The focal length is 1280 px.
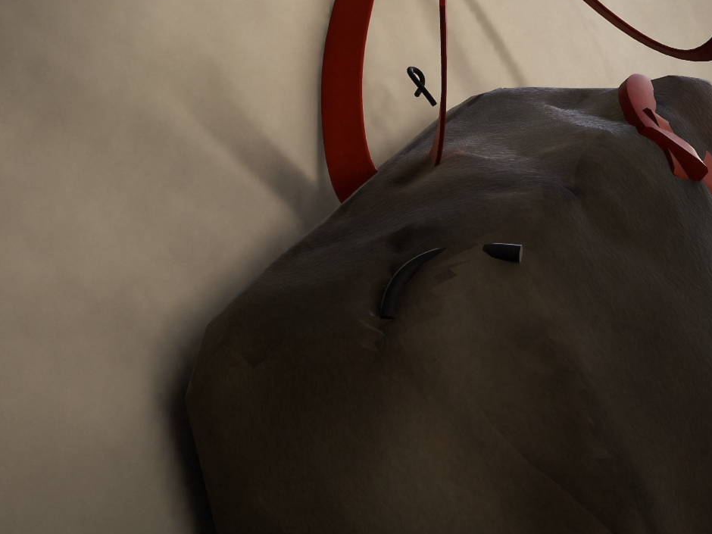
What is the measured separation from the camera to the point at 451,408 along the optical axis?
410 millimetres

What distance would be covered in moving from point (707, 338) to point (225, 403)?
181 mm

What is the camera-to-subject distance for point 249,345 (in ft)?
1.457

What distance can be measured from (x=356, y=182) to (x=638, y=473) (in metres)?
0.217

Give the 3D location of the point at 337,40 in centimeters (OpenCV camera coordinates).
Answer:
(-0.9, -11.2, 63.6)

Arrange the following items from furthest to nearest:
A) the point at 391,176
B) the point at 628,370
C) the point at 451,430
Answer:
1. the point at 391,176
2. the point at 628,370
3. the point at 451,430

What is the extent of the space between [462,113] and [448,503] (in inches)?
11.06

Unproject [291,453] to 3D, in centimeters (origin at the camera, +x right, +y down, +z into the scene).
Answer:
(-2.1, 6.2, 42.5)

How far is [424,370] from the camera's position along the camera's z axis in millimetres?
410

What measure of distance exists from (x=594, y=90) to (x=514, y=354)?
26.3 centimetres

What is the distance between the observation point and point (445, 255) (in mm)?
429

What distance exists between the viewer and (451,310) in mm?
416

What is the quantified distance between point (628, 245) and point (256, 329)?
0.144 meters

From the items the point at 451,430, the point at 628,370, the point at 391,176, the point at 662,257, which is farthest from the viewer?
the point at 391,176

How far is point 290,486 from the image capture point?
428mm

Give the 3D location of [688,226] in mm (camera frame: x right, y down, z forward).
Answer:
(134, -17, 517)

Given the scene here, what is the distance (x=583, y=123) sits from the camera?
545 millimetres

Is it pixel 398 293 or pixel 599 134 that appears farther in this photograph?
pixel 599 134

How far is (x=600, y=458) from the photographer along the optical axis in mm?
409

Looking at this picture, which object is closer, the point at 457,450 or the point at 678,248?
the point at 457,450

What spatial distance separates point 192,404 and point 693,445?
6.98 inches

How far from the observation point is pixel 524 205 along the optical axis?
1.471 ft

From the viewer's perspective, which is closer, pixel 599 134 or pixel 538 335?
pixel 538 335
